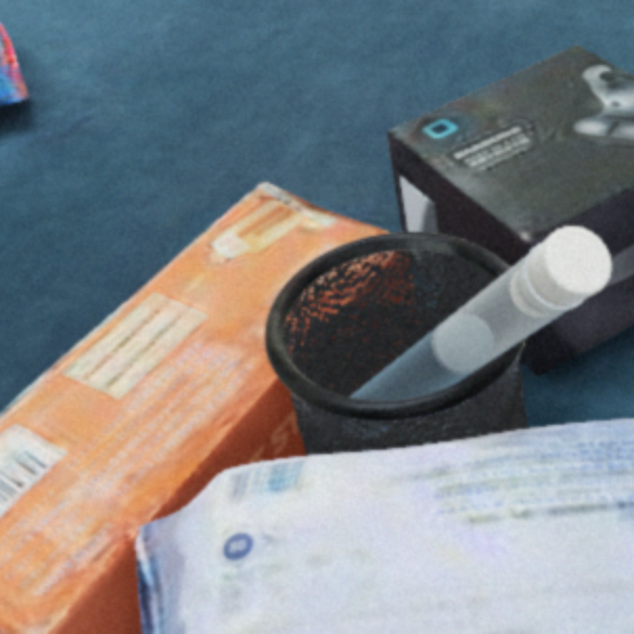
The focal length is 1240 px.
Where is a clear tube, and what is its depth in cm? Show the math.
Position in the image: (499, 314)
Endpoints: (445, 320), (482, 366)
Size in pixels = √((482 - 445)² + (366 - 320)²) = 59 px
Actual size ≈ 1.8 cm
Distance = focal length · actual size / size in pixels = 1240 · 1.8 / 59 = 37.8 cm
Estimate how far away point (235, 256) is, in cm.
52.5
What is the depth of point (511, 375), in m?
0.423
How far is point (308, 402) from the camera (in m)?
0.408
